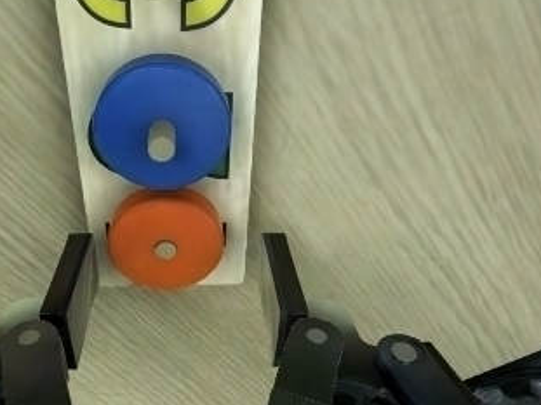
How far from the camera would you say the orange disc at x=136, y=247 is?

5.9 in

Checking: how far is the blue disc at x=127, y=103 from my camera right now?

4.9 in

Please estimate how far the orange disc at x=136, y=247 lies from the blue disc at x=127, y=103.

1.9 in

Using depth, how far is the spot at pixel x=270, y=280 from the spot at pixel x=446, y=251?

3.6 in

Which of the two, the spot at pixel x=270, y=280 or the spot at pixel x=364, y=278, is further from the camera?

the spot at pixel x=364, y=278

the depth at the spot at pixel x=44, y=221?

6.6 in

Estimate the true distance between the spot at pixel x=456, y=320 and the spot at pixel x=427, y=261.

1.5 in

